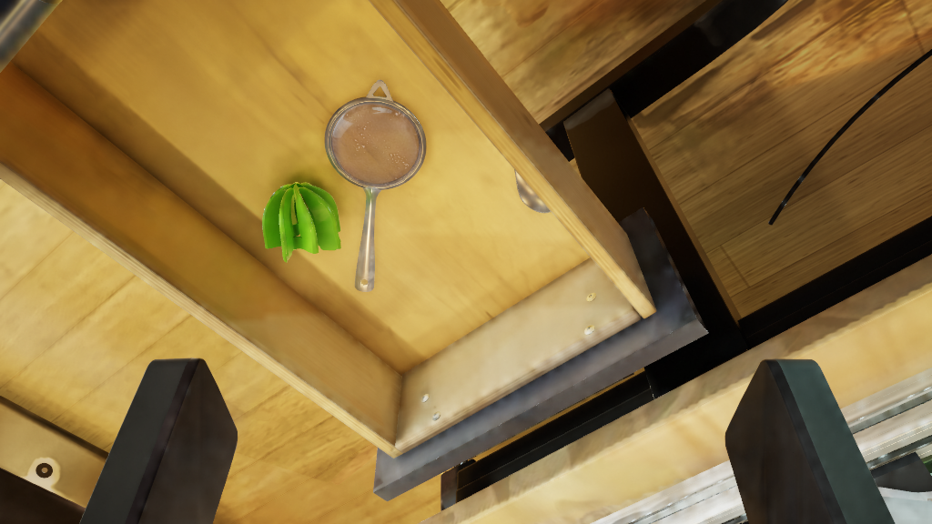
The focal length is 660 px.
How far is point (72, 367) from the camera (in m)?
1.461
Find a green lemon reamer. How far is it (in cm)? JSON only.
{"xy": [294, 213], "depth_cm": 51.9}
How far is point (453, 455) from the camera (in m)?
0.544
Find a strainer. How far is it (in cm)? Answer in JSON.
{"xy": [384, 132], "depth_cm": 47.8}
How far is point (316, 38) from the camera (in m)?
0.453
